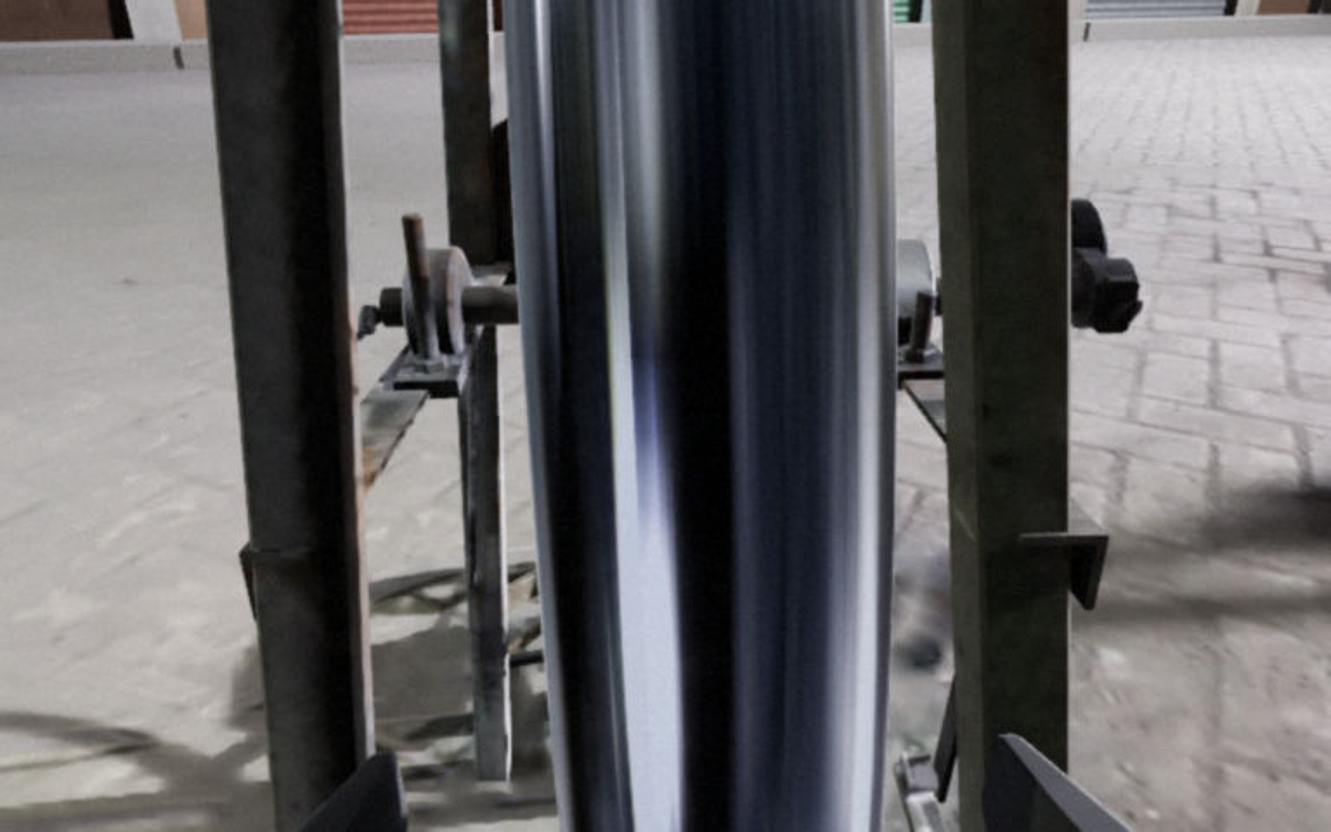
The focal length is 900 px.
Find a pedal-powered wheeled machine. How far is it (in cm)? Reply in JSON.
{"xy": [676, 399], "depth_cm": 10.5}
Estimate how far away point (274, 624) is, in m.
0.263
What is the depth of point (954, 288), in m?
0.248
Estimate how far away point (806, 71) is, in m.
0.101
